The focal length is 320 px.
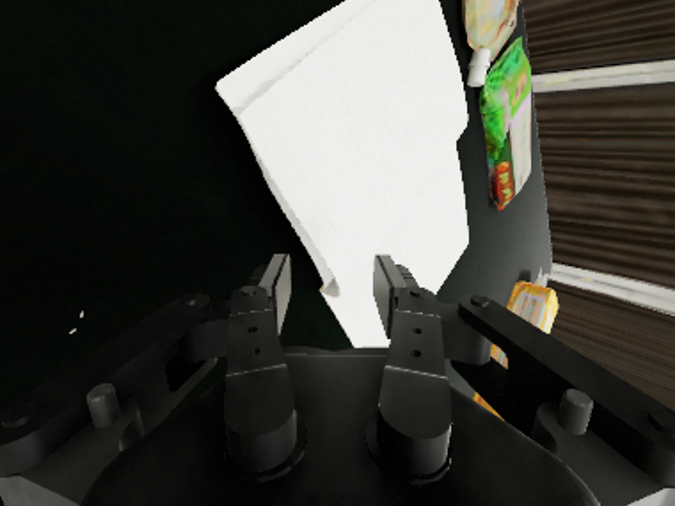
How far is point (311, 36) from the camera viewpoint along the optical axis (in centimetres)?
16.6

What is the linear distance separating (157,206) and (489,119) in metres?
0.351

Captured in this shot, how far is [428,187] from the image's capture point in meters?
0.307

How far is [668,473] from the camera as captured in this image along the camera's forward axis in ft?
0.201

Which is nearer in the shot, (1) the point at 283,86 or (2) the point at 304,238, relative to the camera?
(1) the point at 283,86

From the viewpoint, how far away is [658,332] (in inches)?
35.58

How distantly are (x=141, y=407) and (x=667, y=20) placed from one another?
110.9 cm

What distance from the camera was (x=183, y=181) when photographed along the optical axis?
0.142 m

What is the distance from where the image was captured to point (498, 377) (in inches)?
4.08

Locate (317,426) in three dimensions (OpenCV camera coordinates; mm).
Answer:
(-4, 33, 63)

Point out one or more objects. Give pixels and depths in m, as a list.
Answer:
- folded white paper (375, 174): 0.204 m

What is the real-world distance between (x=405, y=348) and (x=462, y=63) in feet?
1.049

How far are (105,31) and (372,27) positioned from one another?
14.9 centimetres

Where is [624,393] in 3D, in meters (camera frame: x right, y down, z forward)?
(0.059, 0.029, 0.072)

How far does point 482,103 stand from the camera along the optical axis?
0.341 m

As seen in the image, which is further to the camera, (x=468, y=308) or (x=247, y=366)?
(x=468, y=308)

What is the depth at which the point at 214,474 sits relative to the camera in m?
0.054
